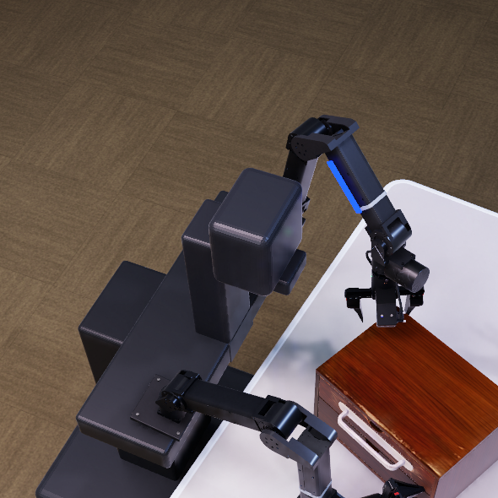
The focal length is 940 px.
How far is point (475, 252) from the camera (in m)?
2.449
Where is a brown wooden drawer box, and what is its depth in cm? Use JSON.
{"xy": [456, 428], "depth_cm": 193.2}
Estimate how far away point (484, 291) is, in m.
2.379
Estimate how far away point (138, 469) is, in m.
2.827
